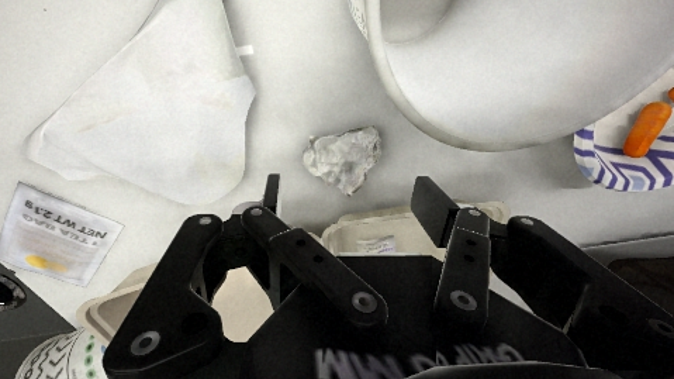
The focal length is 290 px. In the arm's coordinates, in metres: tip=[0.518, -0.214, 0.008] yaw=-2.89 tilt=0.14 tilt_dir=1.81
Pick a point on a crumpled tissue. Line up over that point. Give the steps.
Crumpled tissue: pixel (345, 171)
Going straight down, the gripper lands at: (338, 157)
Error right in the picture ≈ 0.006 m
Error up in the picture ≈ -0.011 m
Picture right, in the arm's axes = (cos(yaw), sin(yaw)) = (cos(-2.89), sin(-2.89)) = (-0.969, -0.249)
Picture up, in the arm's axes = (-sin(yaw), cos(yaw)) = (0.249, -0.969)
Move = error right * picture right + error up * picture up = 0.006 * (-0.969, -0.249) + (-0.011) * (0.249, -0.969) = (-0.009, 0.009) m
New position = tip + move = (0.518, -0.214) + (-0.009, 0.009) = (0.509, -0.205) m
Distance to move = sqrt((-0.009)^2 + 0.009^2) = 0.013 m
Lined up already (within 0.02 m)? 0.013 < 0.02, so yes
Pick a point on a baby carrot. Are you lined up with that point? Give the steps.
Baby carrot: pixel (653, 123)
Going straight down, the gripper lands at: (338, 157)
Error right in the picture ≈ 0.213 m
Error up in the picture ≈ 0.030 m
Picture right, in the arm's axes = (cos(yaw), sin(yaw)) = (cos(-2.89), sin(-2.89)) = (-0.969, -0.249)
Picture up, in the arm's axes = (-sin(yaw), cos(yaw)) = (0.249, -0.969)
Move = error right * picture right + error up * picture up = 0.213 * (-0.969, -0.249) + 0.030 * (0.249, -0.969) = (-0.199, -0.082) m
New position = tip + move = (0.518, -0.214) + (-0.199, -0.082) = (0.319, -0.296) m
Distance to move = sqrt((-0.199)^2 + (-0.082)^2) = 0.215 m
Lined up (within 0.02 m)? 0.215 >= 0.02, so no
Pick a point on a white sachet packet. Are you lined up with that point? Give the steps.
White sachet packet: pixel (35, 233)
Going straight down, the gripper lands at: (338, 157)
Error right in the picture ≈ -0.243 m
Error up in the picture ≈ -0.086 m
Picture right, in the arm's axes = (cos(yaw), sin(yaw)) = (cos(-2.89), sin(-2.89)) = (-0.969, -0.249)
Picture up, in the arm's axes = (-sin(yaw), cos(yaw)) = (0.249, -0.969)
Move = error right * picture right + error up * picture up = -0.243 * (-0.969, -0.249) + (-0.086) * (0.249, -0.969) = (0.214, 0.144) m
New position = tip + move = (0.518, -0.214) + (0.214, 0.144) = (0.732, -0.070) m
Distance to move = sqrt(0.214^2 + 0.144^2) = 0.258 m
Lined up (within 0.02 m)? 0.258 >= 0.02, so no
